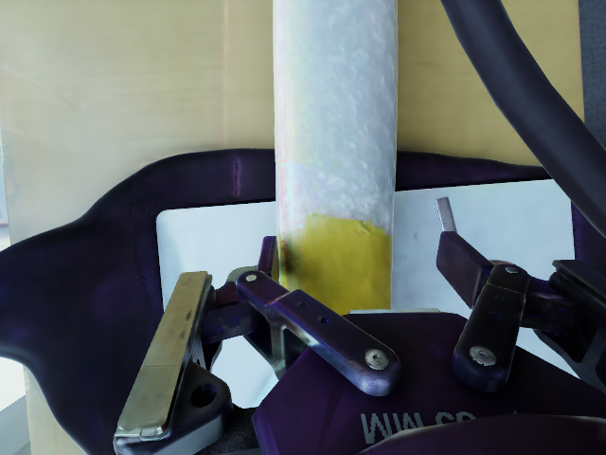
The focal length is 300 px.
- If I'm looking through this camera, how far away is pixel (207, 286)? I need it in millimetres.
- 106 millimetres or so.
- pixel (376, 276) further than 400 millimetres from cam
Answer yes or no.
- no
- At what distance from the camera does pixel (178, 419) appear? I need it in millimetres.
- I'd estimate 64 millimetres.
- At what distance from the camera does pixel (103, 122) appear? I need it in millimetres.
- I'd say 230 millimetres.
- Depth of pixel (94, 43) from the viewer? I need it in millimetres.
- Around 228 millimetres.
- What distance separates pixel (202, 453) from the camera? I need it in millimetres.
- Roughly 65 millimetres.
- If I'm looking through this camera, how far away is pixel (151, 299)? I need it in millimetres.
- Estimated at 202 millimetres.
- I'd like to know the distance between pixel (178, 419) and pixel (202, 453). I need it in millimetres.
- That's roughly 10 millimetres.
